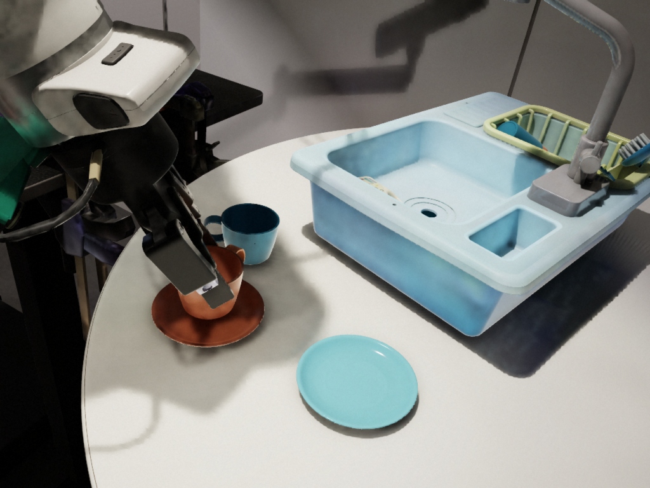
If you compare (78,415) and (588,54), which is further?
(78,415)

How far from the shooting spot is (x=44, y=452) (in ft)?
4.699

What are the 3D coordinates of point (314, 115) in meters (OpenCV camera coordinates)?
(-0.031, -0.382, 1.710)

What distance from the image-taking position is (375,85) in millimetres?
1532

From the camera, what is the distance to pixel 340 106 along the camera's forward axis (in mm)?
1635

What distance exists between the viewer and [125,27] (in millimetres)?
350

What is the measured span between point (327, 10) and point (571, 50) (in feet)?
2.143

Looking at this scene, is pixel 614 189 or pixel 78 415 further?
pixel 78 415

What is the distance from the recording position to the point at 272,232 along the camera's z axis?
563mm

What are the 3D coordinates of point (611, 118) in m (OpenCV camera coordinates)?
(0.264, -0.115, 0.529)

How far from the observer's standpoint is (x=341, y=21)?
1.524 meters

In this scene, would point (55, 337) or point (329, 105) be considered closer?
point (55, 337)

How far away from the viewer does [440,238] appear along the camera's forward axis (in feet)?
1.569

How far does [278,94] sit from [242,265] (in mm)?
1371

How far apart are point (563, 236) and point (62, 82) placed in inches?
16.07

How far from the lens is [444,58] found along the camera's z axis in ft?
4.520

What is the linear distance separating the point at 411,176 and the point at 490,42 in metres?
0.751
